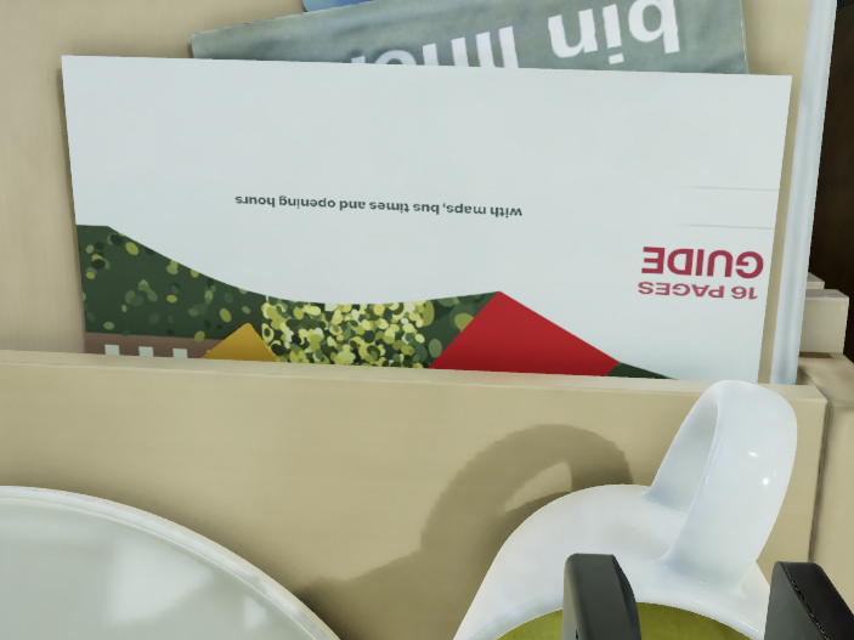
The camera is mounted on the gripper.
Prompt: Does the point at 61,411 lie left or right of the jaws?
Response: Left.

Prompt: The point at 782,200, relative to the gripper: left side or right side?
Response: Right.

Prompt: if the hand moves 30 centimeters straight ahead, does it still fall short of the point at 61,411
Response: No.

Prompt: how far forward along the tool axis is the point at 782,200 relative to the finger tips
[centimetres]
Response: 17.6 centimeters.

Prompt: Along the gripper frame's vertical axis, how far is the point at 782,200 from where the gripper points (centimetres)?
Response: 4.8 centimeters up.

